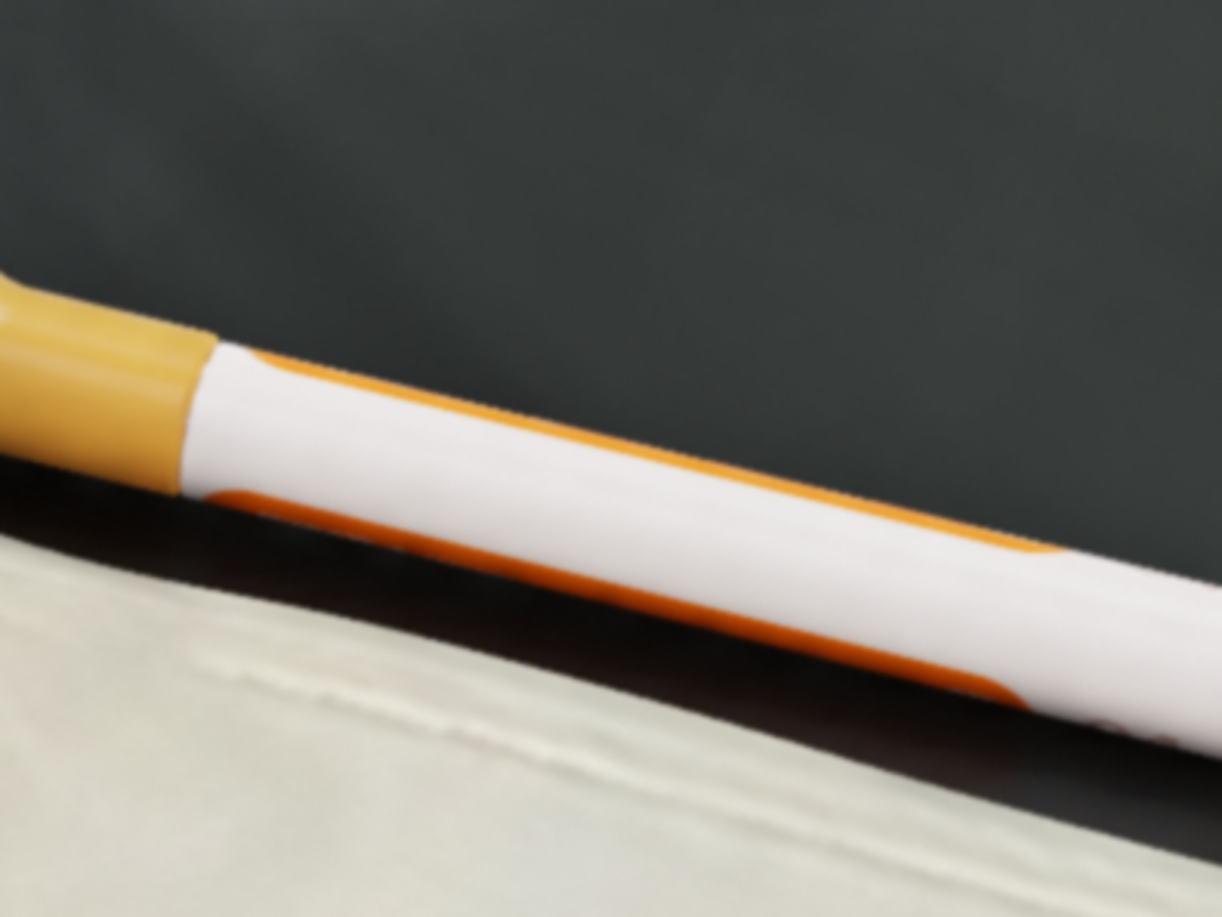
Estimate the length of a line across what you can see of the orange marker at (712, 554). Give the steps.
True size ≈ 1.0 cm
Opposite edges: (695, 626), (734, 469)
Size in pixels = √((734 − 695)² + (626 − 469)²) = 162 px
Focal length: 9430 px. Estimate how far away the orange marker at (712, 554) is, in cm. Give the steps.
Depth = focal length × true size / size in pixels = 9430 × 1.0 / 162 = 58.2 cm
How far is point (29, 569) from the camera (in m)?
0.588
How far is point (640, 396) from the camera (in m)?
0.622
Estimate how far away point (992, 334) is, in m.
0.632
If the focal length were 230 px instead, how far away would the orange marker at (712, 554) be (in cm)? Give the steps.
Depth = focal length × true size / size in pixels = 230 × 1.0 / 162 = 1.4 cm
